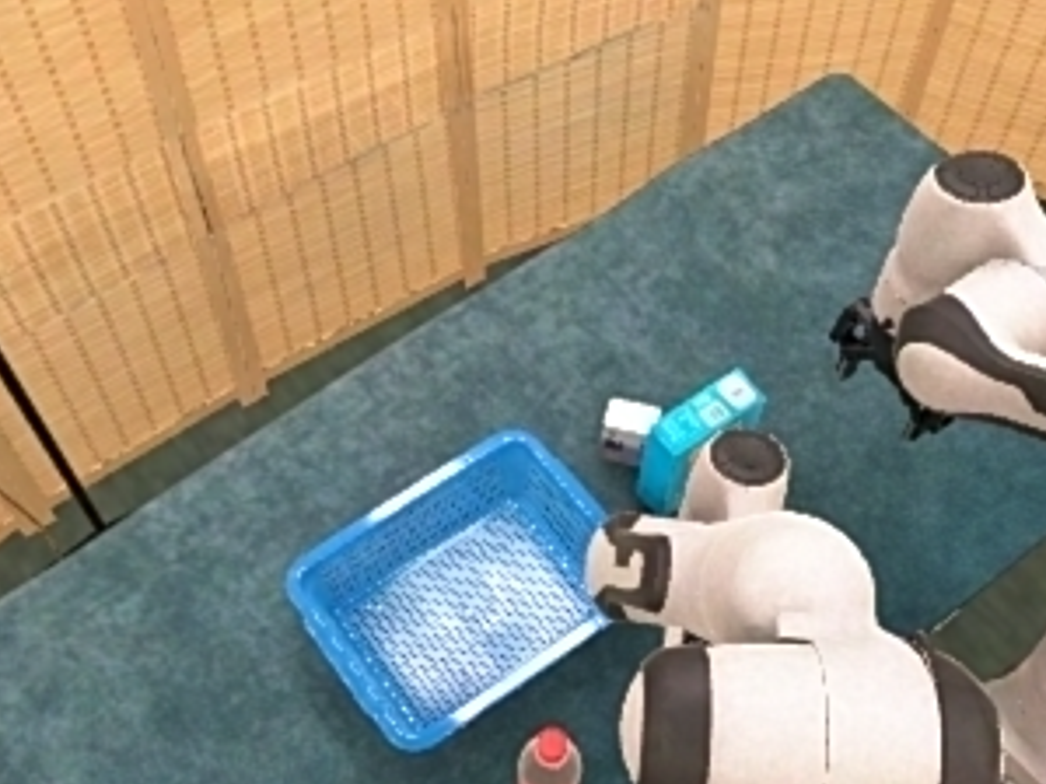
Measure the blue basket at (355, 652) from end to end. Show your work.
Actual size ≈ 35.5 cm
Edge pixels: (336, 671), (594, 499)
Size in pixels = √((594 − 336)² + (671 − 499)²) = 310 px
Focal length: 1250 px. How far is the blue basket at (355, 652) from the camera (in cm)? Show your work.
Depth = focal length × actual size / size in pixels = 1250 × 35.5 / 310 = 143.1 cm
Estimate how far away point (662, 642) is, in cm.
146.4
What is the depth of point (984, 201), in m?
0.981
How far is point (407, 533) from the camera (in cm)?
149.5
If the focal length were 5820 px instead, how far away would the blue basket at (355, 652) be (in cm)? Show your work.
Depth = focal length × actual size / size in pixels = 5820 × 35.5 / 310 = 666.5 cm
